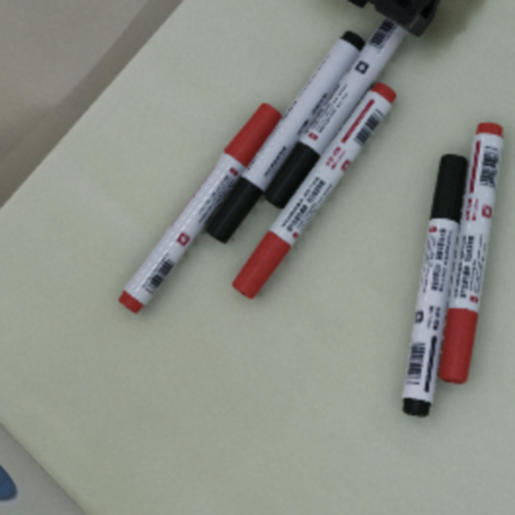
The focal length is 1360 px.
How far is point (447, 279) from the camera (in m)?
0.702
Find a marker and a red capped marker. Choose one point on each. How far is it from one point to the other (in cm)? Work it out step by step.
Marker: pixel (387, 41), depth ≈ 75.2 cm
Red capped marker: pixel (471, 246), depth ≈ 70.0 cm
Difference in the image plane ≈ 11.8 cm
Depth difference = 75.2 − 70.0 = 5.2 cm
Total distance = √(difference in the image plane² + depth difference²) = √(11.8² + 5.2²) = 12.9 cm
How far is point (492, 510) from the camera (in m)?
0.672
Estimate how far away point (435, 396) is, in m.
0.698
